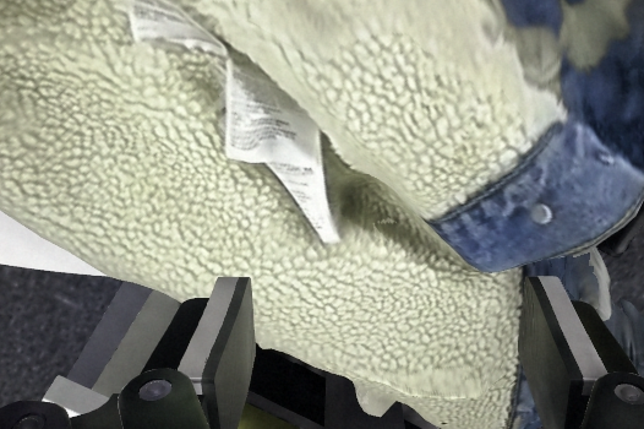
The TCP, moving up or down in the tool frame to center on point <625, 331>, needs to go 15.7 cm down.
Measured left/right from the fingertips, point <36, 243> sits 21.1 cm to the left.
Relative to my fingers, point <625, 331> is on my right.
